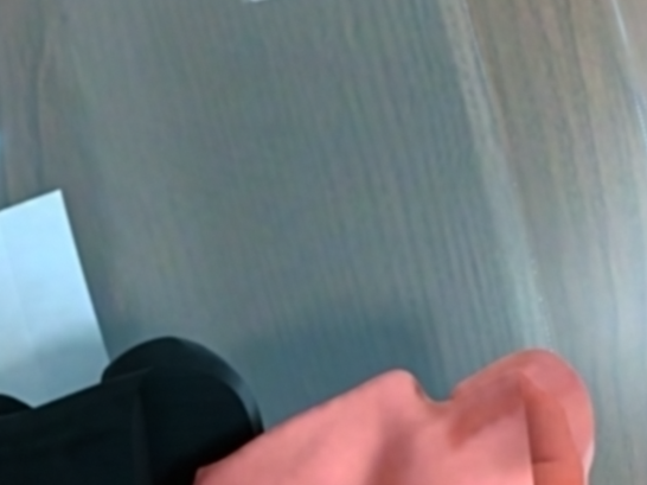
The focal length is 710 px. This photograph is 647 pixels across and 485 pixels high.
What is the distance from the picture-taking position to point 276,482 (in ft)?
0.507

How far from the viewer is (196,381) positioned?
0.585ft

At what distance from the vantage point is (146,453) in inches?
6.76

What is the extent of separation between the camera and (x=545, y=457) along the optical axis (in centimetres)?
14.9

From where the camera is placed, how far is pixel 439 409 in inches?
6.14

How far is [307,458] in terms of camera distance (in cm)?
15.8

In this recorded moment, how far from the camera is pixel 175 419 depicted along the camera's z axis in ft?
0.584

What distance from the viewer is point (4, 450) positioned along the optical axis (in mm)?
151
